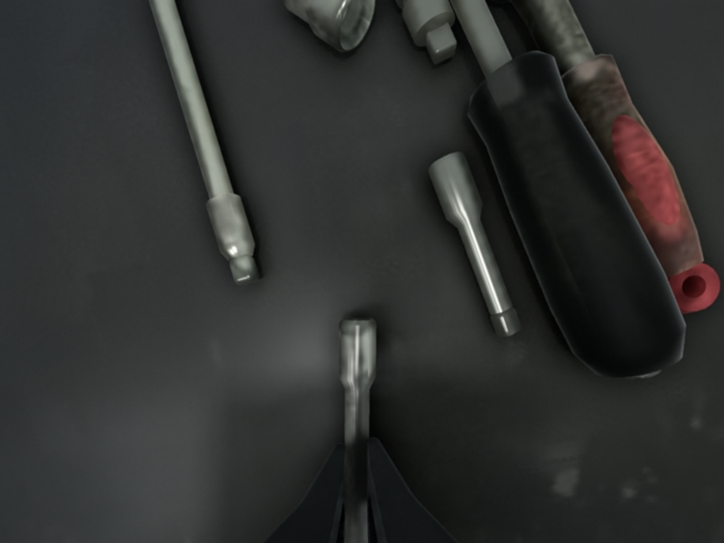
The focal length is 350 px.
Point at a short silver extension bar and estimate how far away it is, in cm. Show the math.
Location: (456, 193)
Edge pixels: (444, 156), (510, 334)
Span in the image = sqrt((510 - 444)^2 + (334 - 156)^2) = 190 px
Physical span: about 5.5 cm
Depth = focal length * physical span / span in the image = 350 * 5.5 / 190 = 10.1 cm
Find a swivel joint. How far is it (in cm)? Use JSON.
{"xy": [437, 20], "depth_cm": 9.9}
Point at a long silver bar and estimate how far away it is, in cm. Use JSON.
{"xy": [234, 225], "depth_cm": 10.3}
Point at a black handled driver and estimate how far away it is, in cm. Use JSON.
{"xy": [574, 209], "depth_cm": 8.6}
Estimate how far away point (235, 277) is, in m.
0.105
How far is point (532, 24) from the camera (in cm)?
10.1
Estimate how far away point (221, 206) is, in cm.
10.3
